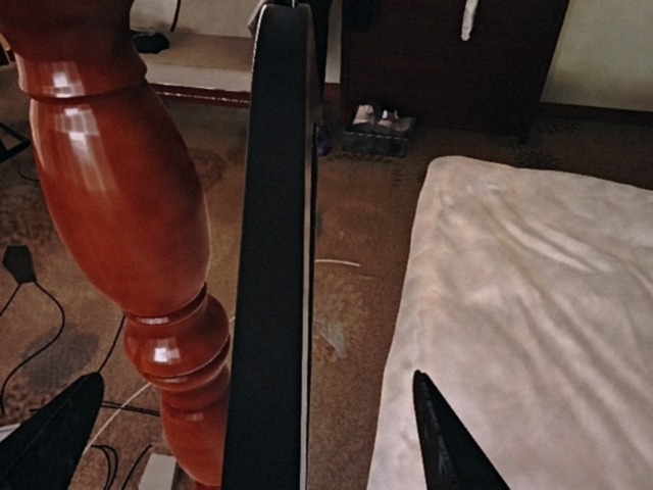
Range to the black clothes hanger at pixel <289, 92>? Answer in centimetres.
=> Roughly 11.1 cm from the viewpoint.
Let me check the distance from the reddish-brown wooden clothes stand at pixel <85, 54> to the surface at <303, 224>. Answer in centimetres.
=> Just about 13.4 cm.
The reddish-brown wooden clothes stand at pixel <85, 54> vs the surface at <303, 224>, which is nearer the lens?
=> That's the surface at <303, 224>.
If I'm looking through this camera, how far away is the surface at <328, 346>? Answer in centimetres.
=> Its depth is about 162.8 cm.
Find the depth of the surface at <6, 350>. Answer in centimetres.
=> Depth: 160.7 cm.
